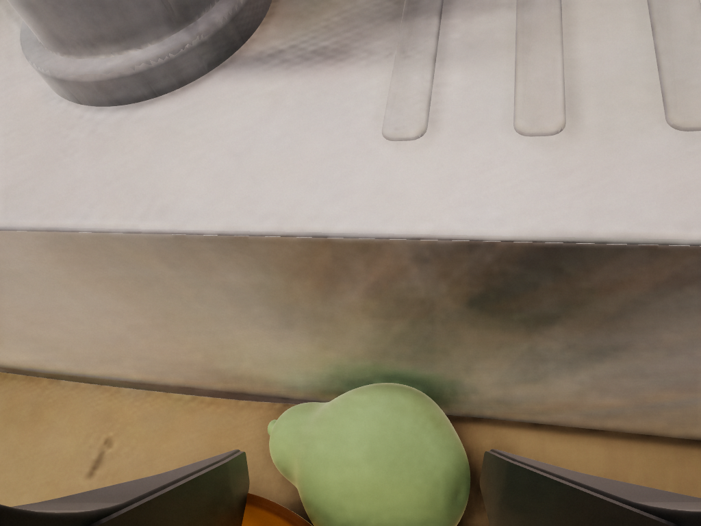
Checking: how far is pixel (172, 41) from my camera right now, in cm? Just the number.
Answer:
8.8
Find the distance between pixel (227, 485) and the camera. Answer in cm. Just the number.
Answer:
10.4
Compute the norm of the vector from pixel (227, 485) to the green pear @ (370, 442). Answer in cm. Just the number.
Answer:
3.0
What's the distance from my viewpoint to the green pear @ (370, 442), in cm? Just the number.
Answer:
10.8
